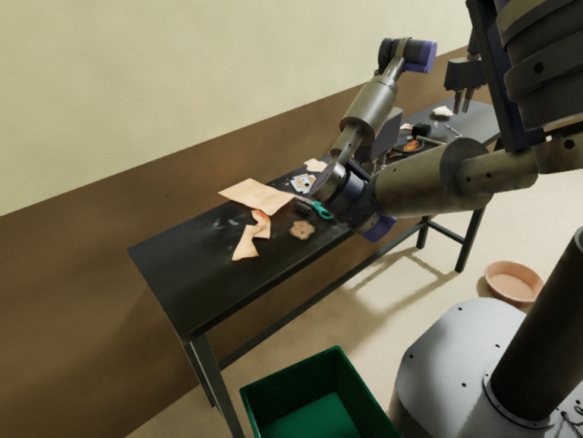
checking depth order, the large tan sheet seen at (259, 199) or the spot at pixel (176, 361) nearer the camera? the large tan sheet seen at (259, 199)
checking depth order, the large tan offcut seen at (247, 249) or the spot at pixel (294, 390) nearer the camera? the large tan offcut seen at (247, 249)
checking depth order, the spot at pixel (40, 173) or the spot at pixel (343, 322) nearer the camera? the spot at pixel (40, 173)
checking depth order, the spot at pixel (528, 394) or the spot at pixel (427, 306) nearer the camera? the spot at pixel (528, 394)
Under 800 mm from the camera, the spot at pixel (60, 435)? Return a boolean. false
